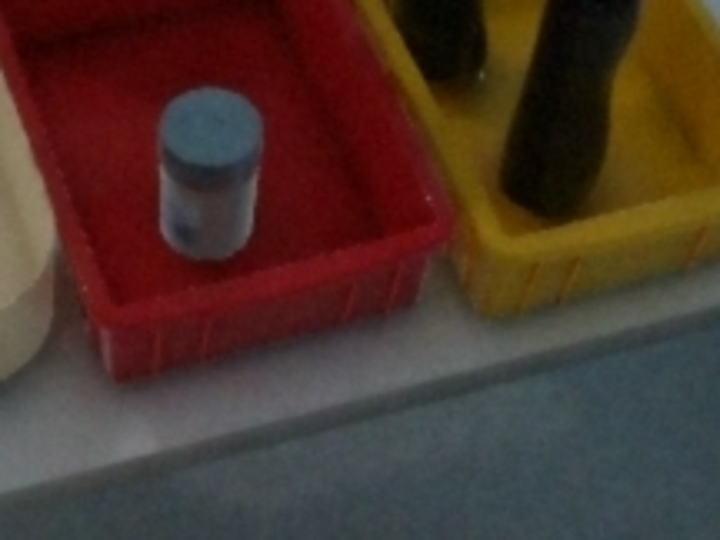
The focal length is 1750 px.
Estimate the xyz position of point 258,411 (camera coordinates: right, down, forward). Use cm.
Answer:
(-4.9, 6.8, 84.6)

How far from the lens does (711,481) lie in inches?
67.37

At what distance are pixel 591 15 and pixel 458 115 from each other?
0.17m

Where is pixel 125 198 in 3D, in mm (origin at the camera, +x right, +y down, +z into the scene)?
(-122, -37, 905)

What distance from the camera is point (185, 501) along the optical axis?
1.64 m

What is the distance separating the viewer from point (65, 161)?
914 millimetres

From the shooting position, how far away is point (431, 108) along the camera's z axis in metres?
0.87

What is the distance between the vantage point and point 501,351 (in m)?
0.88

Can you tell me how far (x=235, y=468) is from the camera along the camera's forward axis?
5.457 ft

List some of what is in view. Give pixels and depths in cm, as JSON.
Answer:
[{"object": "black cylinder", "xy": [571, 101], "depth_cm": 85.3}]

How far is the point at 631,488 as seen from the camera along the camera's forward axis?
1697 mm

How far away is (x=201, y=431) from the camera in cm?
83.6
